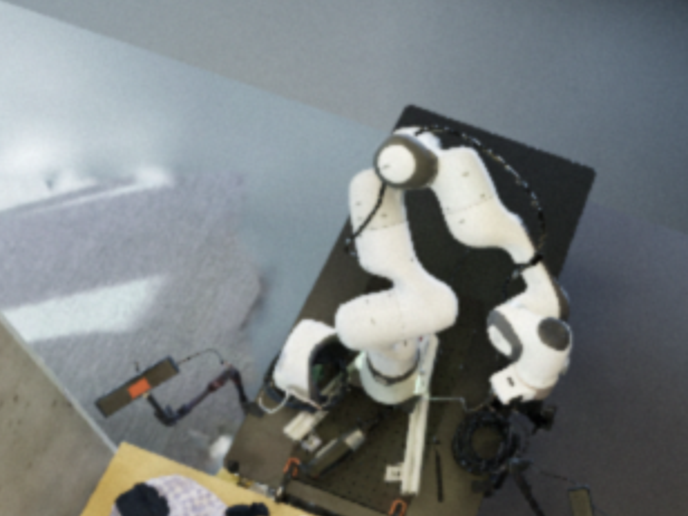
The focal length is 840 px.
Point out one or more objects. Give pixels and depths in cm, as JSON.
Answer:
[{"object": "purple checkered garment", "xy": [202, 503], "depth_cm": 191.6}, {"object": "white curved shell", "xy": [304, 374], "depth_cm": 194.2}, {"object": "black cylinder", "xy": [316, 467], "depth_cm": 193.9}]

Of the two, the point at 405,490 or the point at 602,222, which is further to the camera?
the point at 602,222

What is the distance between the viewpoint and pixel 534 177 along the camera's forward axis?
2.400 m

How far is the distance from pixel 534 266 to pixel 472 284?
57.1cm

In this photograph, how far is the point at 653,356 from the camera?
2967 millimetres

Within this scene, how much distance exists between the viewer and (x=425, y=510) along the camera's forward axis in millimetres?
1932

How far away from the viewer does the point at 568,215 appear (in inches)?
91.89

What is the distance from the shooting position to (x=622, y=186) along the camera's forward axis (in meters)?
3.344

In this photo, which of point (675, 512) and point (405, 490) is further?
point (675, 512)

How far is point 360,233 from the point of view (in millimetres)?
1668

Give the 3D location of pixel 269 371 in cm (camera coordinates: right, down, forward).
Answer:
(-18.0, 28.2, 209.8)

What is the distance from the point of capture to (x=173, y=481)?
1933mm

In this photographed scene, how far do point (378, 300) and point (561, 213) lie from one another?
867mm

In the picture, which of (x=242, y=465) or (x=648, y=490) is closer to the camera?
(x=242, y=465)

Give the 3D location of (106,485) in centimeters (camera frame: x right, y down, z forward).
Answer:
(-54.0, 52.4, 198.0)

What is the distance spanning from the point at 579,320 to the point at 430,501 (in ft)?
4.383

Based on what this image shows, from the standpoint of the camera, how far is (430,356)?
204.0 centimetres

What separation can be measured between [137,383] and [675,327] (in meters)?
2.105
